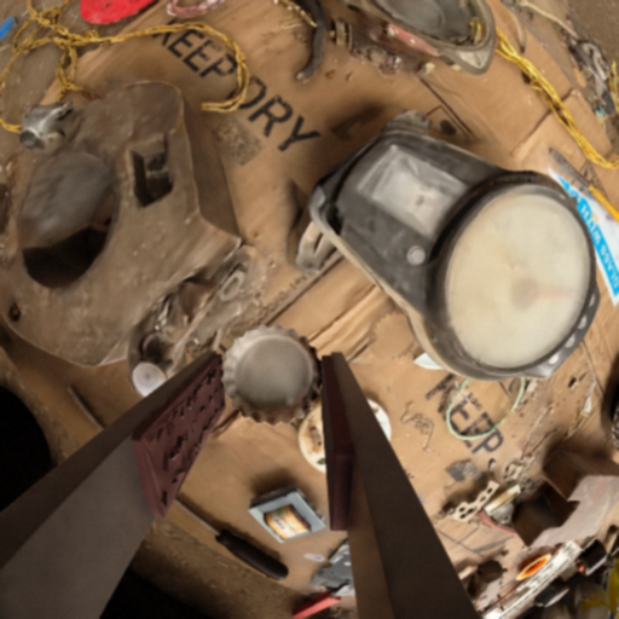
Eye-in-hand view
**Question:** The cream block at column 468, row 507 closer than the metal bottle cap at column 270, row 382?
**Answer:** Nope

**Question:** Give the range difference of point column 41, row 473 relative to the pink coil at column 172, row 4.
**Answer:** Close to 5.7 cm.

**Question:** Does the gap between the lens and point column 559, row 108 exceed 41 cm?
**Answer:** Nope

